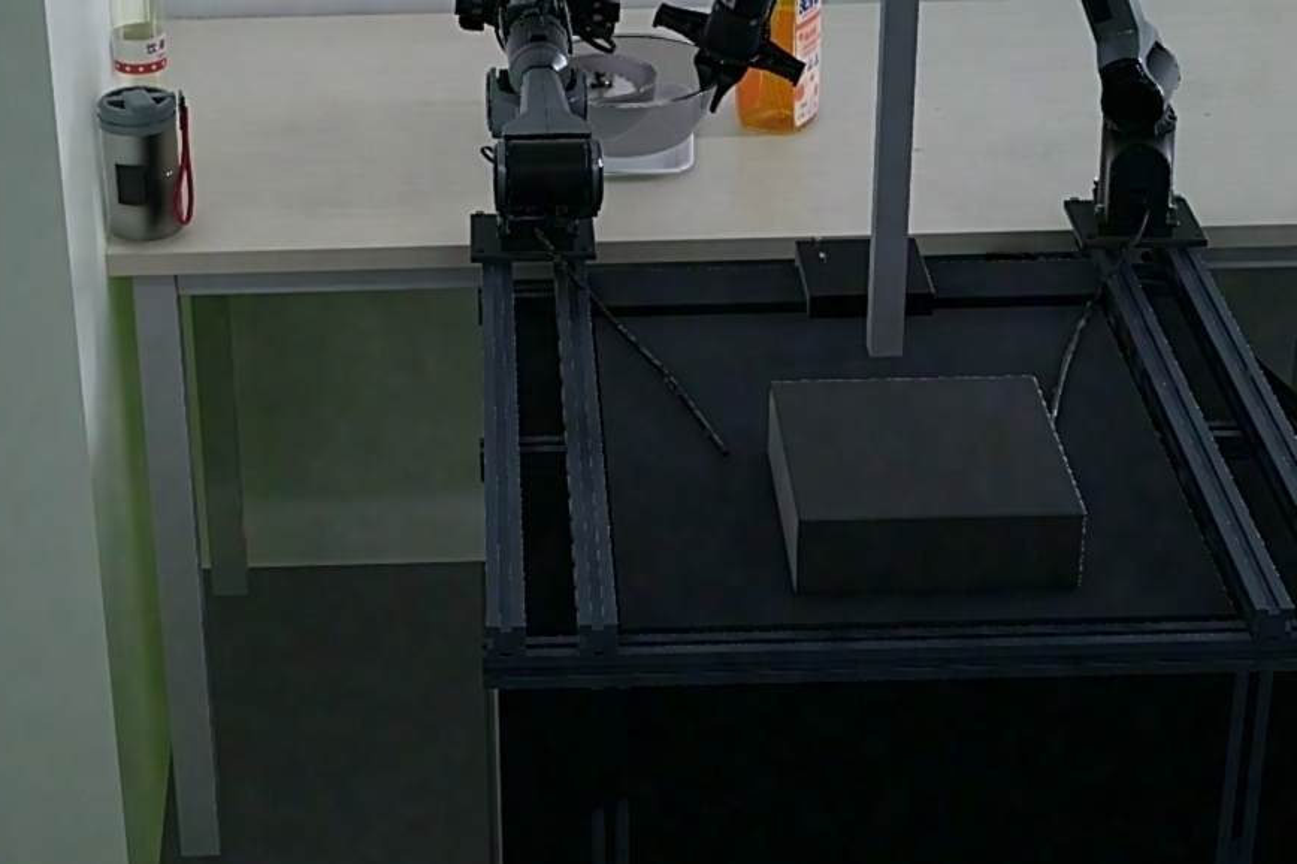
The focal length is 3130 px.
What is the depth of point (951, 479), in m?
2.54
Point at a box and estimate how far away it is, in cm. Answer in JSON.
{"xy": [901, 482], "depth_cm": 254.0}
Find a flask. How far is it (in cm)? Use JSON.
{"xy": [130, 115], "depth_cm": 310.9}
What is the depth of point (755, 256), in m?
3.18
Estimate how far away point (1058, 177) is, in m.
3.29
